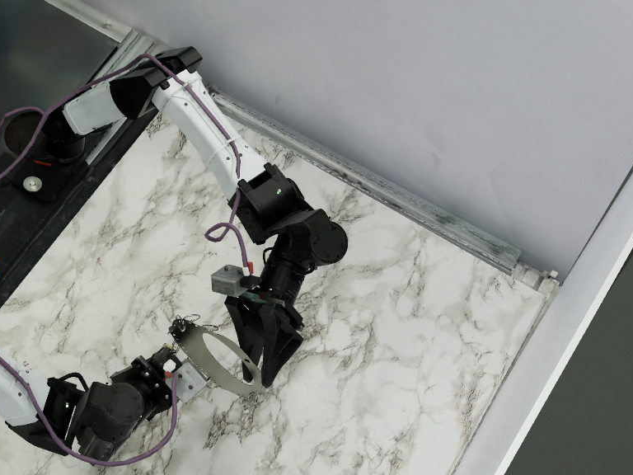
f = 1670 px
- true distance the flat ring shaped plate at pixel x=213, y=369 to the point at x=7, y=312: 0.39 m
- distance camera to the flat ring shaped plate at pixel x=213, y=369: 2.31 m
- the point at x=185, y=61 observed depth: 2.28 m
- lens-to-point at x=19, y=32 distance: 2.80 m
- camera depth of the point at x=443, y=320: 2.65 m
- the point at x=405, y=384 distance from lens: 2.57 m
